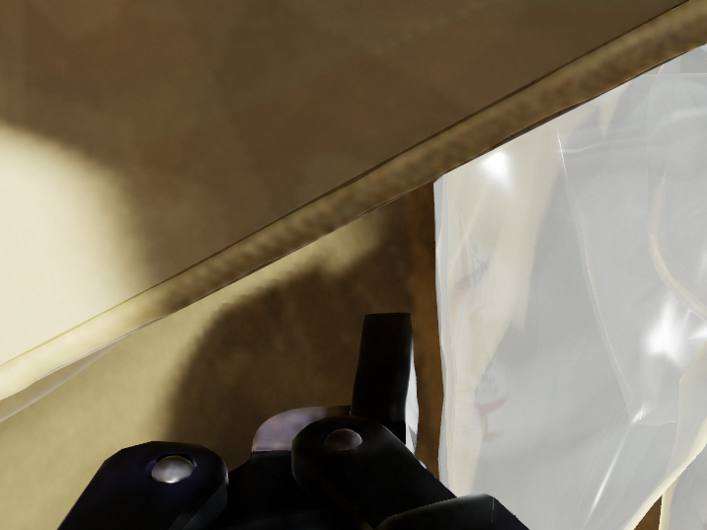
The arm's lateral step to align the jaws with the spot at (x=266, y=328) is 5.3 cm to the left.
In its own frame, the gripper should go toward the spot at (x=427, y=395) by 2.4 cm to the left and 3.3 cm down.
From the fingertips, the distance to the spot at (x=309, y=326) comes to 5.3 cm.
In the pointing direction, the distance still to close between the jaws and the spot at (x=266, y=328) is 1.2 cm.
